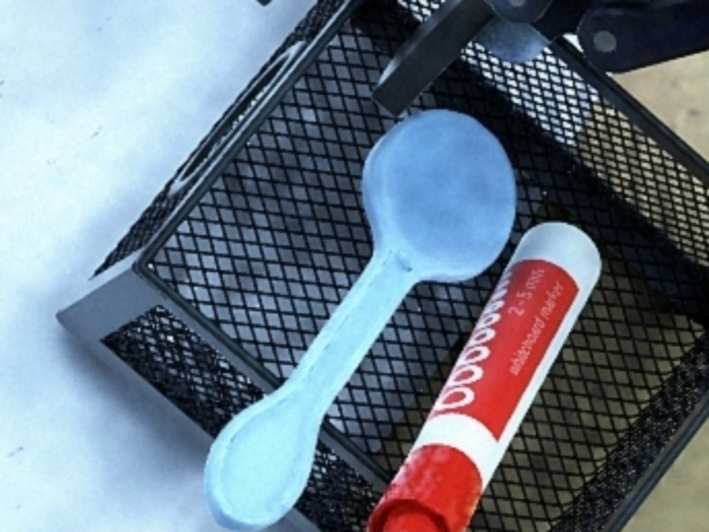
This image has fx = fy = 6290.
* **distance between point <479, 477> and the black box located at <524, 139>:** 12 centimeters
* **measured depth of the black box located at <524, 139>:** 134 centimeters
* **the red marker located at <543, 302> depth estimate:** 129 centimeters
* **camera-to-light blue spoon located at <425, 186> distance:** 132 centimeters
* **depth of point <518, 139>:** 134 centimeters
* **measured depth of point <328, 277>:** 132 centimeters
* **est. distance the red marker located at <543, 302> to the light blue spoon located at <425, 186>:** 4 centimeters
